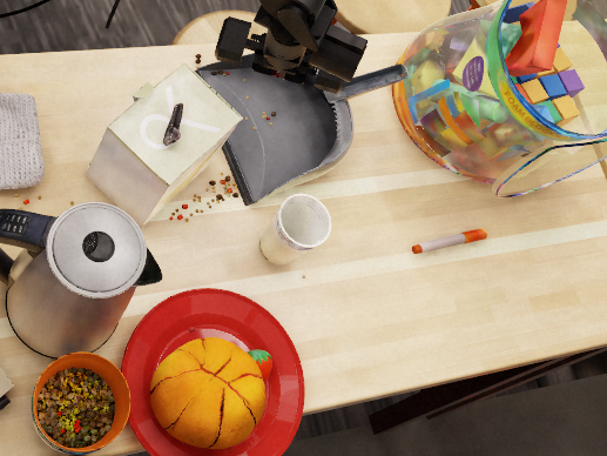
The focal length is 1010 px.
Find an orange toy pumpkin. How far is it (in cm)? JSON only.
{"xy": [183, 394], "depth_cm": 127.1}
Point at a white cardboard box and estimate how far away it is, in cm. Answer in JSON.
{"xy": [140, 173], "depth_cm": 135.1}
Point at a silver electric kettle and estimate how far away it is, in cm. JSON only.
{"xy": [98, 279], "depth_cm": 116.5}
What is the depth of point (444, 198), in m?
1.657
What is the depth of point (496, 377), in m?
2.005
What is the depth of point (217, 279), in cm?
145.7
